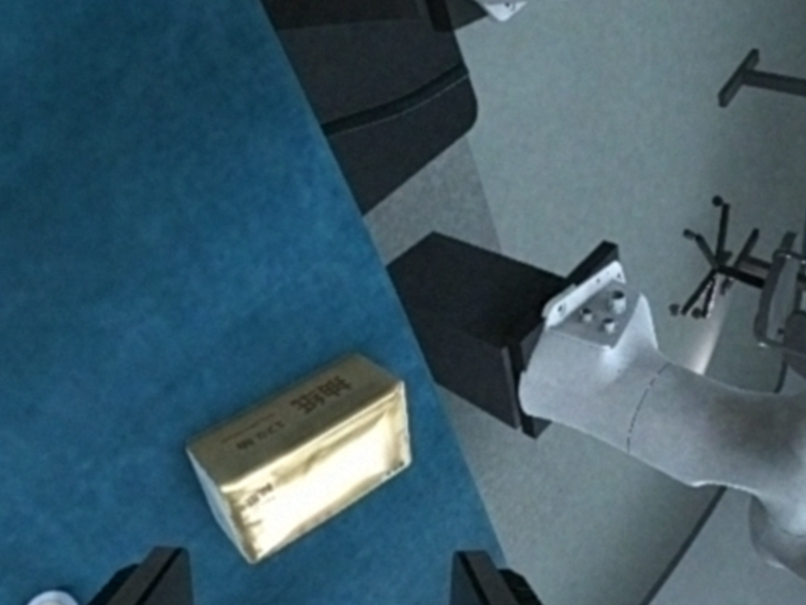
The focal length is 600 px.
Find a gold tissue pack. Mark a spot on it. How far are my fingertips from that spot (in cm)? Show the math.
Where the fingertips would meet: at (320, 594), depth ≈ 12.3 cm
Gold tissue pack: at (273, 483), depth ≈ 39.5 cm
Ahead = object depth - fingertip depth = 39.5 - 12.3 = 27.2 cm
Right of the fingertips ≈ -4.5 cm
Down from the fingertips ≈ 5.4 cm
Straight-line distance = √(ahead² + right² + down²) = √(27.2² + (-4.5)² + 5.4²) = 28.1 cm
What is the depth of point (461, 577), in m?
0.11
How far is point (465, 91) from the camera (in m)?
1.10
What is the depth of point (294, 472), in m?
0.40
